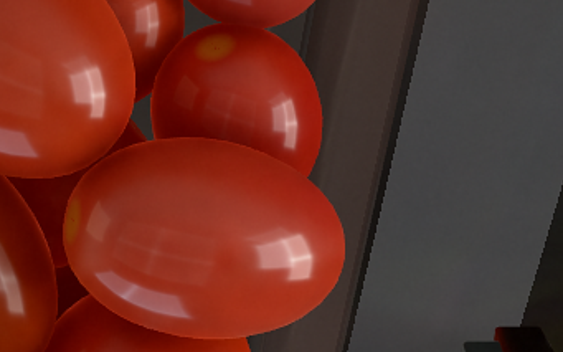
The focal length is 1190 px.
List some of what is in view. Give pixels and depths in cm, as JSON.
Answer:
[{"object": "red cherry tomato", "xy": [53, 50], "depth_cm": 12.0}]

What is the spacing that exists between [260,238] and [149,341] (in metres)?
0.021

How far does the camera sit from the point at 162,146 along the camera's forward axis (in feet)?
0.423

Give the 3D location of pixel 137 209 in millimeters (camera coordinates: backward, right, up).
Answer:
(-123, -15, -3)

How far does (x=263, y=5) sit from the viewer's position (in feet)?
0.462

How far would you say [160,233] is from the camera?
0.123m

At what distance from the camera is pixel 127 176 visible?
12.5 cm

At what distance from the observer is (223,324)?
0.423 ft

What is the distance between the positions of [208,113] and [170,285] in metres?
0.025

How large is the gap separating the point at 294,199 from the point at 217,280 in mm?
13

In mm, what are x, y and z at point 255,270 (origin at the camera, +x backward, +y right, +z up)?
(-126, -3, -10)

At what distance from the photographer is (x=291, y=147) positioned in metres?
0.144

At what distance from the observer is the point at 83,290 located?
15.9cm

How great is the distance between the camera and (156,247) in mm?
123

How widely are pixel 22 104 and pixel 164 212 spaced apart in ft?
0.059
